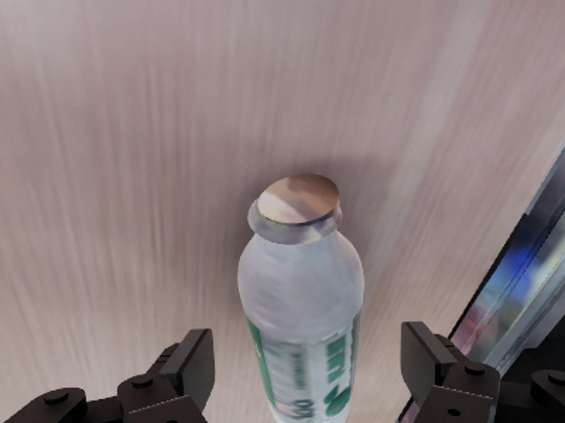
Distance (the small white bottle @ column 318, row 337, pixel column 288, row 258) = 28 millimetres
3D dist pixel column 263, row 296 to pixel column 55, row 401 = 56 millimetres
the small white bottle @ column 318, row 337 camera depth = 121 millimetres
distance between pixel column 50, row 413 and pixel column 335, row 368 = 84 millimetres
